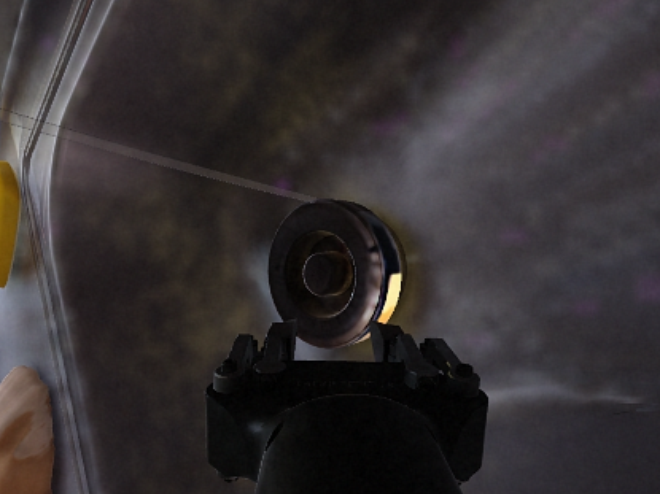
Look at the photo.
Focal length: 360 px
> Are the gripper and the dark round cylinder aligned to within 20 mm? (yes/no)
yes
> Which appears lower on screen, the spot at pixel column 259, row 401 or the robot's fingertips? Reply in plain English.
In the picture, the spot at pixel column 259, row 401 appears lower than the robot's fingertips.
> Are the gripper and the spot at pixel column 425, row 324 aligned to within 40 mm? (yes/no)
no
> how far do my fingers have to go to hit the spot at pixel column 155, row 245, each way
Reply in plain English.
In the tool frame, the spot at pixel column 155, row 245 is offset from the fingertips by 184 mm to the left, 35 mm up and 161 mm forward.
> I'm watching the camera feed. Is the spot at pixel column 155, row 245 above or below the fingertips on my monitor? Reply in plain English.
In the shot, the spot at pixel column 155, row 245 is above the fingertips.
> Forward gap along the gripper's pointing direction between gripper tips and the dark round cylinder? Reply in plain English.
Depth-wise, along the approach, the dark round cylinder lies in front of the fingers by 106 mm.
